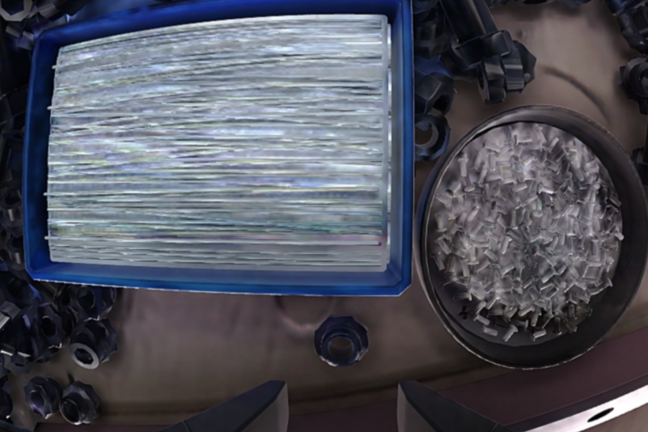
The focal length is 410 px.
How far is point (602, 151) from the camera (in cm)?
12.8
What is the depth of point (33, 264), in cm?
9.4
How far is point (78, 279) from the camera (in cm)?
9.3
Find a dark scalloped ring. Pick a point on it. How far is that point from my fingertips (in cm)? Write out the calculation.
Where the fingertips would meet: pixel (342, 402), depth ~ 9.3 cm
Dark scalloped ring: pixel (337, 324), depth ~ 13.2 cm
Forward = object depth - fingertip depth = 13.2 - 9.3 = 3.9 cm
Right of the fingertips ~ -0.2 cm
Down from the fingertips ~ -1.0 cm
Straight-line distance = sqrt(forward**2 + right**2 + down**2) = sqrt(3.9**2 + (-0.2)**2 + (-1.0)**2) = 4.0 cm
